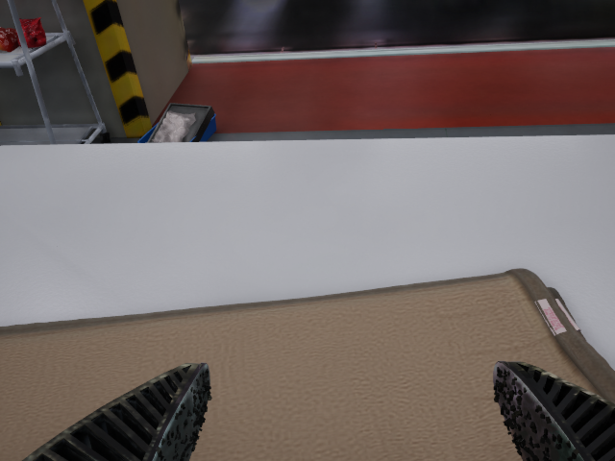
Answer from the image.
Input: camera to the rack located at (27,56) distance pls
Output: 174.6 cm from the camera.
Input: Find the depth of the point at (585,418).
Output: About 11.8 cm from the camera.
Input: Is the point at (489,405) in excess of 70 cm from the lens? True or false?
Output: False.
